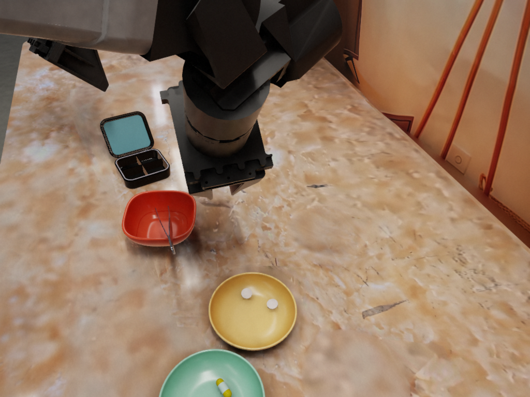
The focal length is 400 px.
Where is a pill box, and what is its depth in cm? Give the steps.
Position in the image: (142, 168)
Opposite edges: (113, 157), (154, 140)
Size in the image = sqrt((154 - 113)^2 + (157 - 140)^2) = 44 px
Actual size: about 7.0 cm
Depth = focal length * actual size / size in the image = 400 * 7.0 / 44 = 63.6 cm
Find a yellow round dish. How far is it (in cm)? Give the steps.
Position in the image: (227, 304)
Opposite edges: (208, 311), (296, 311)
Size in the image = 296 - 208 = 88 px
Actual size: about 9.8 cm
Depth = focal length * actual size / size in the image = 400 * 9.8 / 88 = 44.5 cm
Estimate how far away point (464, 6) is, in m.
0.58
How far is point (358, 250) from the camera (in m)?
0.55
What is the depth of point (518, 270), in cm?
53.8
